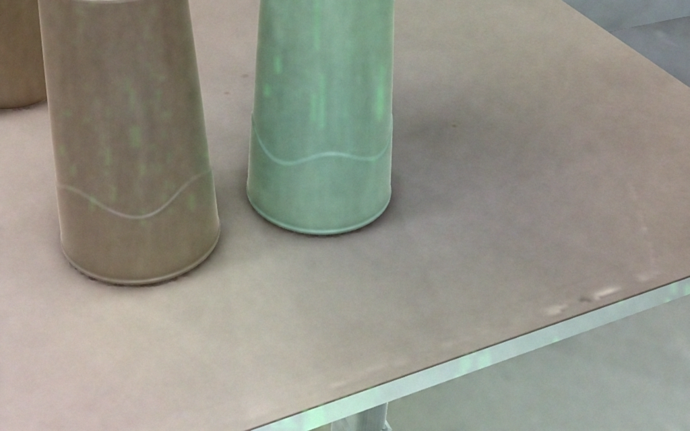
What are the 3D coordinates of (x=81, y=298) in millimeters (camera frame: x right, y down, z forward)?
(-139, 44, 469)

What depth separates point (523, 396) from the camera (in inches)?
62.24

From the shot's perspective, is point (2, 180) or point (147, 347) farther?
point (2, 180)

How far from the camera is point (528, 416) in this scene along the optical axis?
154.6 centimetres

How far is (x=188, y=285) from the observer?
481 millimetres

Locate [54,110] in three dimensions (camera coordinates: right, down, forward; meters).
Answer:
(-0.141, -0.051, 0.432)

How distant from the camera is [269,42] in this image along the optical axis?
463 millimetres

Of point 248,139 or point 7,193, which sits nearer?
point 7,193

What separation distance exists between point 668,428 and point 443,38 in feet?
3.55

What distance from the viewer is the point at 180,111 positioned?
435 millimetres

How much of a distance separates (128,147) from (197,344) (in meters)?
0.10

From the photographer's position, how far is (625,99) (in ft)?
2.16

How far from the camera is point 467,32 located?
2.388 ft

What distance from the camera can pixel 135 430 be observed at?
0.41 m

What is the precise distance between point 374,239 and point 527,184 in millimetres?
116

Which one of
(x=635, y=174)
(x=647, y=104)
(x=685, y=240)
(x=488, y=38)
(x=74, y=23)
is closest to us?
(x=74, y=23)

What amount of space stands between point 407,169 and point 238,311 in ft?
0.54
